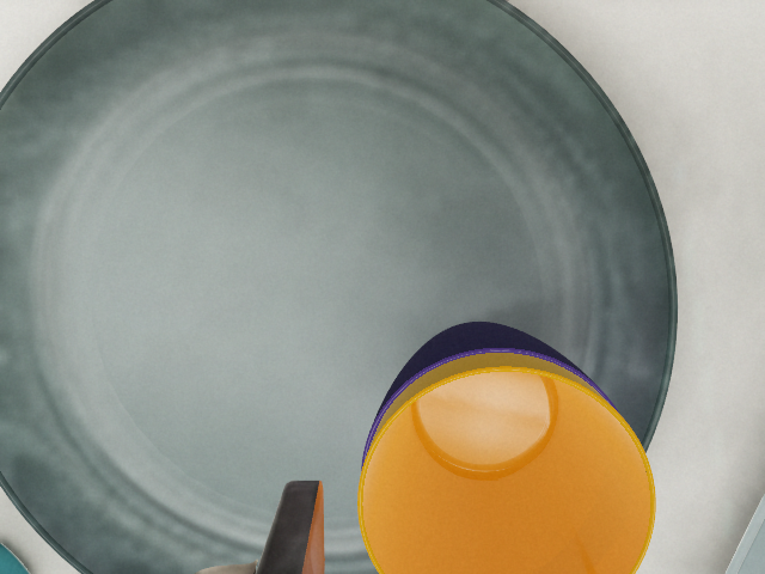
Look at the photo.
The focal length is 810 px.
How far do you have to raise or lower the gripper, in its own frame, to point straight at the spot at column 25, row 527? 9.0 centimeters down
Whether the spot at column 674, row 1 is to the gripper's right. yes
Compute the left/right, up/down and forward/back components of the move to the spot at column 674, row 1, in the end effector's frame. 6.7 centimeters right / 11.5 centimeters up / 14.7 centimeters forward
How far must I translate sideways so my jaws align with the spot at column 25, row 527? 18.3 centimeters left
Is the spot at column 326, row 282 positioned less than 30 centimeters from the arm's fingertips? yes
